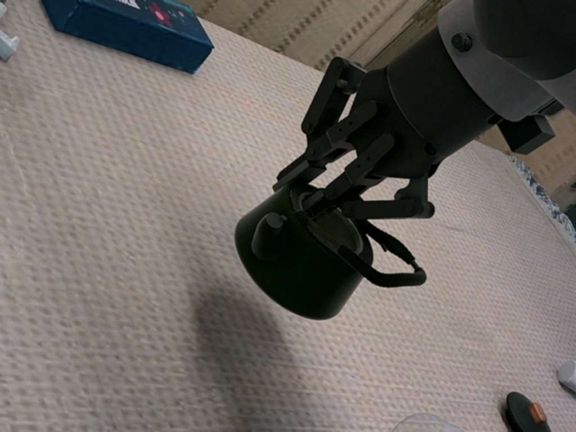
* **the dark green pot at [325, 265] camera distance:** 697 mm.
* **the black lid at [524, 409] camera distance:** 974 mm.
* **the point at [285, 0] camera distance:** 1340 mm.
